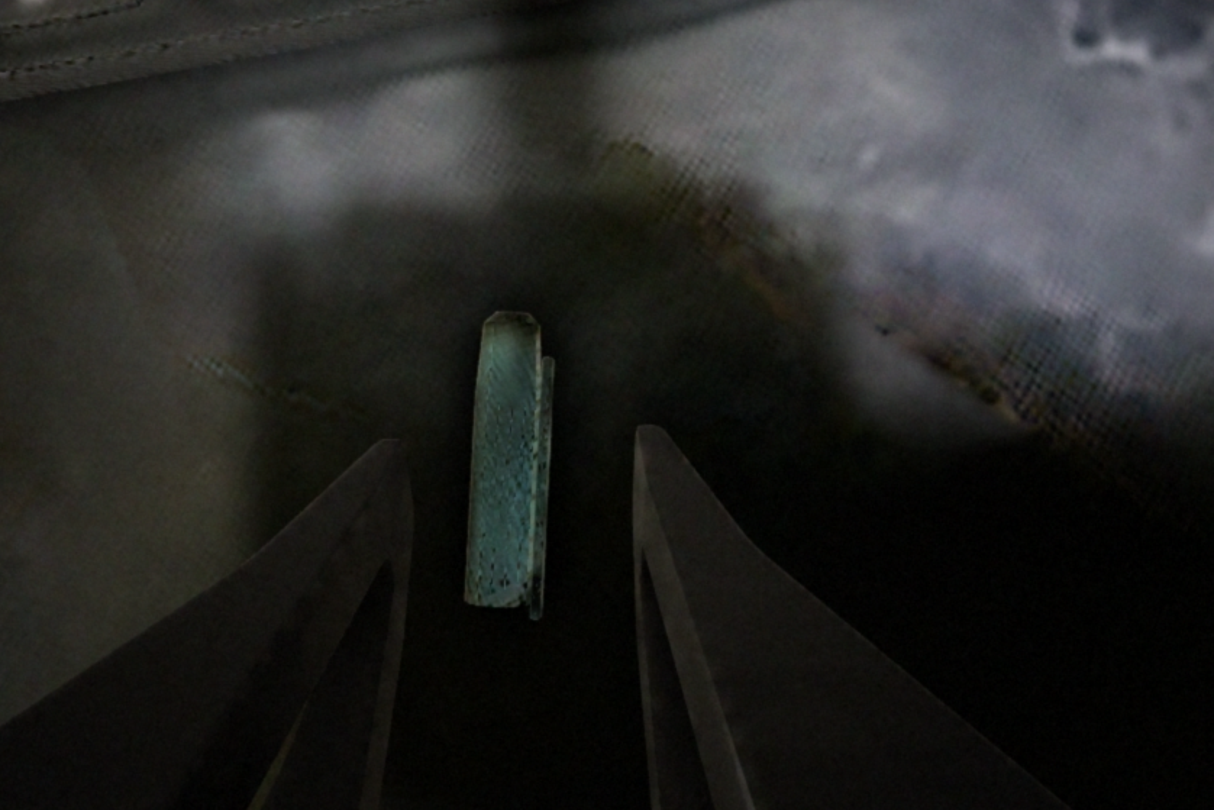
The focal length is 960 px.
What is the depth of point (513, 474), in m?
0.159
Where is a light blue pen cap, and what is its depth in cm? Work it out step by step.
Position in the image: (523, 481)
Endpoints: (503, 607), (517, 311)
Size in the image = √((517 - 503)² + (607 - 311)²) = 296 px
Physical size ≈ 4.9 cm
Depth = focal length × physical size / size in the image = 960 × 4.9 / 296 = 15.9 cm
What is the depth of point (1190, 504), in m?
0.172
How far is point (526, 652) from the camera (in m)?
0.170
